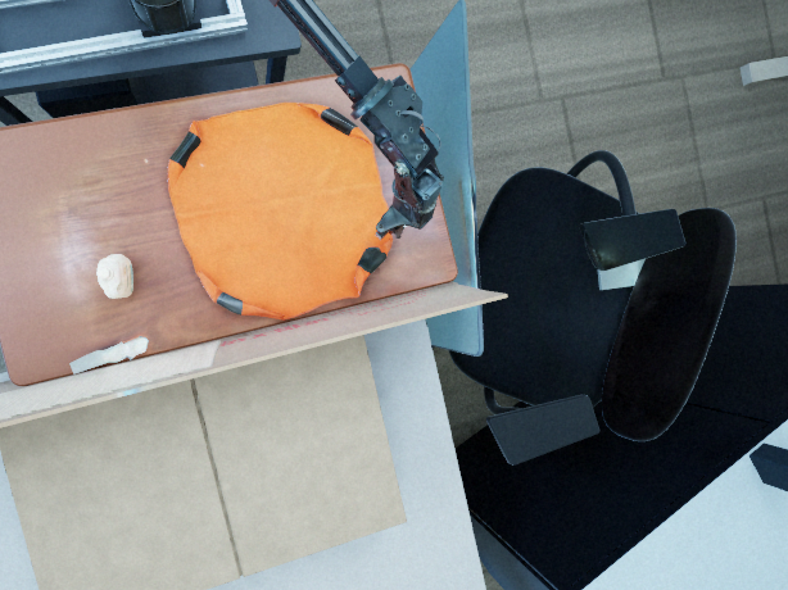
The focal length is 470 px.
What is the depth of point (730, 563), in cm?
90.7
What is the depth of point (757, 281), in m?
1.79
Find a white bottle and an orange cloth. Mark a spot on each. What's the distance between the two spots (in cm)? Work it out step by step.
White bottle: pixel (118, 290), depth ≈ 60.9 cm
Orange cloth: pixel (281, 255), depth ≈ 69.6 cm
Gap in the image plane ≈ 20.6 cm
Depth gap = 69.6 - 60.9 = 8.7 cm
Distance = sqrt(gap in the image plane^2 + depth gap^2) = sqrt(20.6^2 + 8.7^2) = 22.4 cm
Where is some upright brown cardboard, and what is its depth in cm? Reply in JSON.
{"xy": [279, 339], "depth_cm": 60.9}
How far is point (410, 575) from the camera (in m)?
0.86
